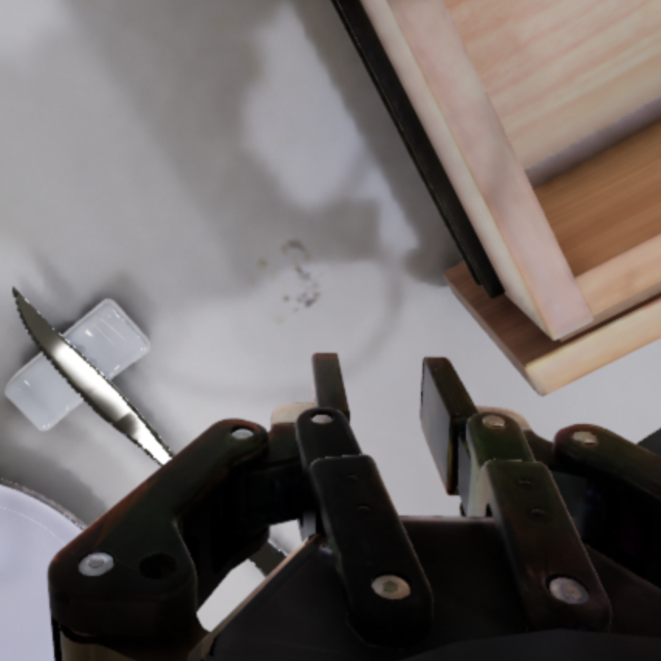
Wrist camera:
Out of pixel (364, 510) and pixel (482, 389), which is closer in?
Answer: Pixel (364, 510).
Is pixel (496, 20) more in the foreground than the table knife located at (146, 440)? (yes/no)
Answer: Yes.
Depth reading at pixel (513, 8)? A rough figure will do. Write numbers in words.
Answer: Twenty-eight centimetres.
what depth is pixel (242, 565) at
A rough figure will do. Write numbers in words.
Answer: Forty centimetres.
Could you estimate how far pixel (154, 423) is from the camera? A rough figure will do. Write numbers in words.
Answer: Thirty-seven centimetres.
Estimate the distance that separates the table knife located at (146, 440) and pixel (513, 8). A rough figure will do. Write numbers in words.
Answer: Twenty-six centimetres.
